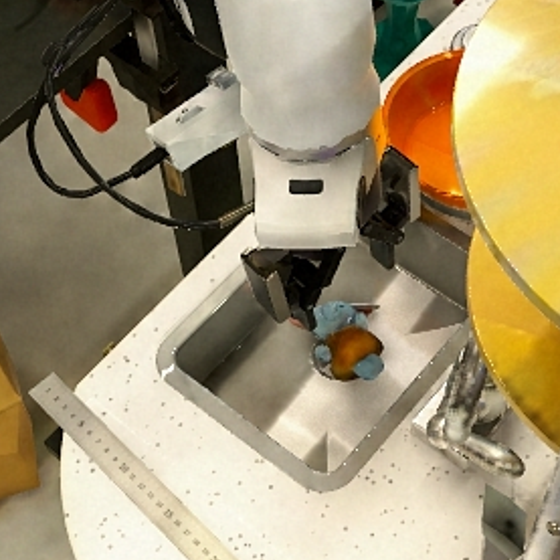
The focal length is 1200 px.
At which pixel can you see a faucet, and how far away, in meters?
[470,385], 0.713 meters

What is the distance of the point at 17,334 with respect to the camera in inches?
63.29

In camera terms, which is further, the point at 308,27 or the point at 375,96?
the point at 375,96

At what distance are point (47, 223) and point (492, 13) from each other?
123.7 centimetres

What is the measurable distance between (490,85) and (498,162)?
0.137ft

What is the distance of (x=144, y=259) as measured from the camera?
1662mm

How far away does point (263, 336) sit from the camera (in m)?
1.014

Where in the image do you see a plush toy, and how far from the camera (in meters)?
(354,362), 0.972 meters

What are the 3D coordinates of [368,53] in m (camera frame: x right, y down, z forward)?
(0.051, -0.129, 0.685)

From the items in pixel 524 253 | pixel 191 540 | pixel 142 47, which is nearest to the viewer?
pixel 524 253

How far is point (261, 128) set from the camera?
72.0cm

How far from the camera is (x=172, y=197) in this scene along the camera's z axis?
1.347 meters

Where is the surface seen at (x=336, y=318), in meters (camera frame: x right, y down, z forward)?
(0.046, 0.031, 0.976)

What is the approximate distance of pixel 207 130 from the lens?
2.613ft

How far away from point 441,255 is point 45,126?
0.957 m

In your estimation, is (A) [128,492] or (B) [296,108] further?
(A) [128,492]

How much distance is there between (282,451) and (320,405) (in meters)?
0.101

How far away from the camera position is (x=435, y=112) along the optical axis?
40.35 inches

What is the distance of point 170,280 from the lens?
1.643 metres
